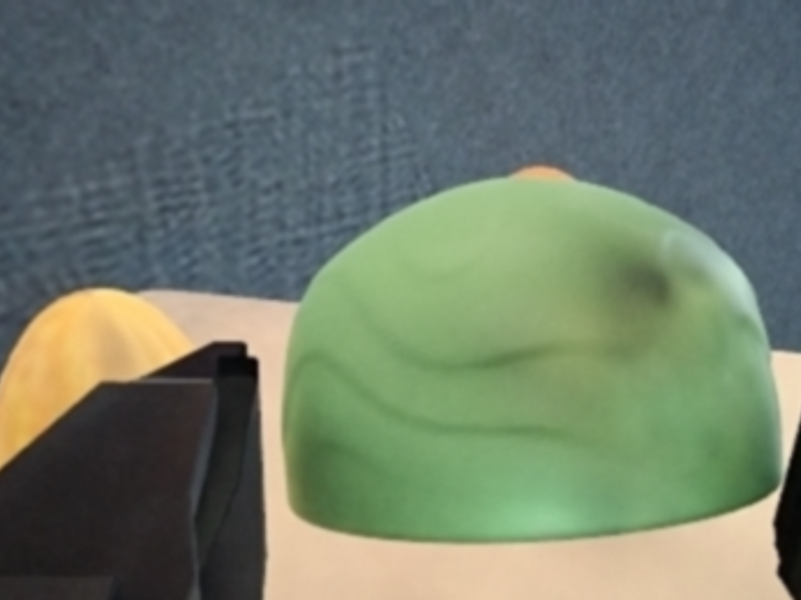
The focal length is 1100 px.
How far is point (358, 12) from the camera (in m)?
0.298
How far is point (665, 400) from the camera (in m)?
0.093
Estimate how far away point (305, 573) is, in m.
0.148
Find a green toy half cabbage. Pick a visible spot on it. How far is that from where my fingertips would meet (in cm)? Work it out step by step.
Where the fingertips would meet: pixel (534, 417), depth ≈ 10.3 cm
Green toy half cabbage: pixel (605, 310), depth ≈ 9.2 cm
Forward = object depth - fingertip depth = 9.2 - 10.3 = -1.1 cm
Right of the fingertips ≈ 0.5 cm
Down from the fingertips ≈ -1.0 cm
Distance = sqrt(forward^2 + right^2 + down^2) = sqrt((-1.1)^2 + 0.5^2 + (-1.0)^2) = 1.6 cm
